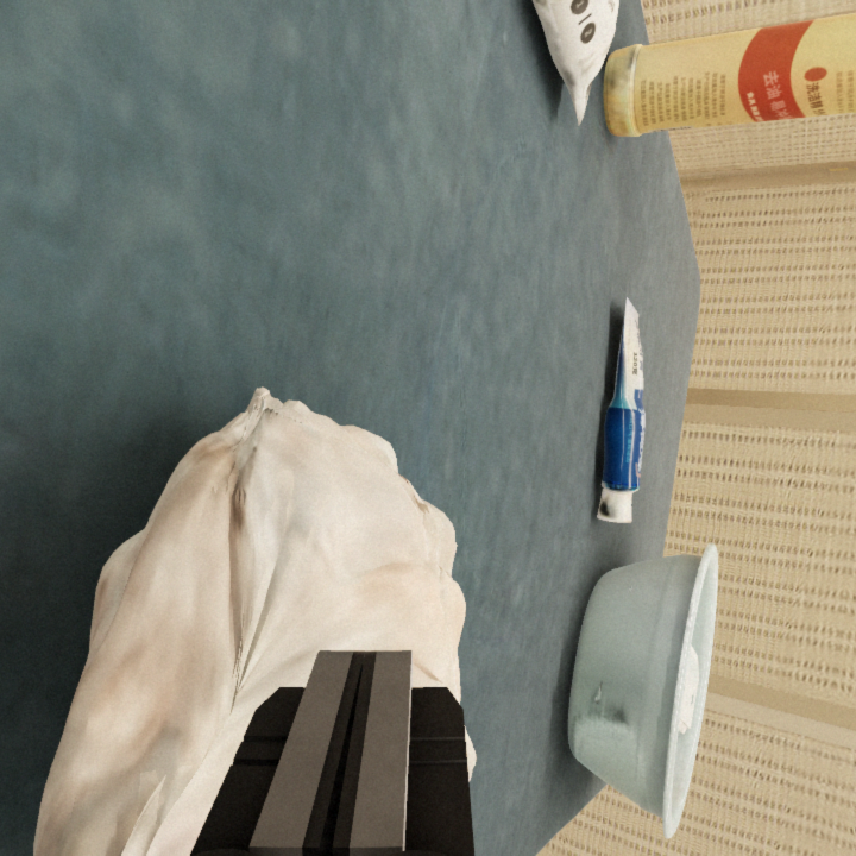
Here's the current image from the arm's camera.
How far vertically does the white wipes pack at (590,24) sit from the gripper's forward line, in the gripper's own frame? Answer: up 0.194 m
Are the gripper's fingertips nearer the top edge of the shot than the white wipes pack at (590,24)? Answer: no
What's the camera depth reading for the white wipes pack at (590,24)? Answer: 0.360 m
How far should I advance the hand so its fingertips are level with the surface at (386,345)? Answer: 0.195 m
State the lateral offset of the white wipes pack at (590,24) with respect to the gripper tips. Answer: right 0.091 m
